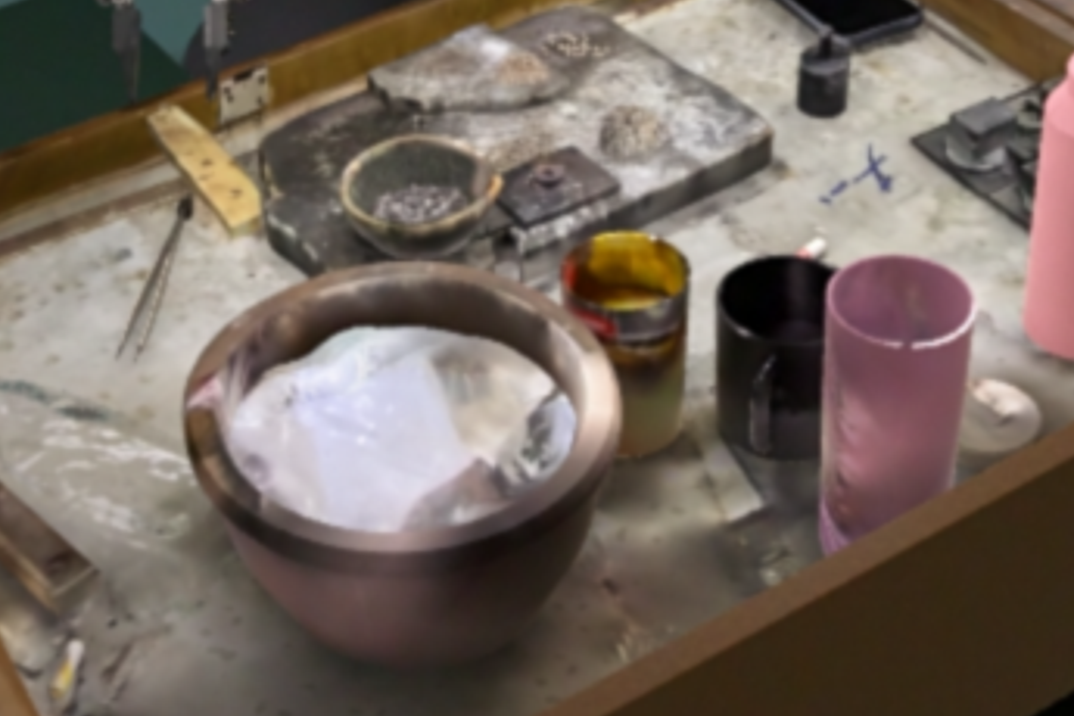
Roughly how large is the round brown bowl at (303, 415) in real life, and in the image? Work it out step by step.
Real size ~ 22.9 cm
Edge pixels: (266, 299), (555, 587)
Apparent size = sqrt((555 - 266)**2 + (587 - 299)**2) = 408 px
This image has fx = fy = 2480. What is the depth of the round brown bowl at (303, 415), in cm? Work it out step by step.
Depth = focal length * real size / apparent size = 2480 * 22.9 / 408 = 139.2 cm
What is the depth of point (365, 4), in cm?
266.0
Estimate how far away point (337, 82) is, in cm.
191.3
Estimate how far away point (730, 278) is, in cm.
140.8
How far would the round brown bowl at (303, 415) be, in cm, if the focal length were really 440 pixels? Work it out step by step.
Depth = focal length * real size / apparent size = 440 * 22.9 / 408 = 24.7 cm
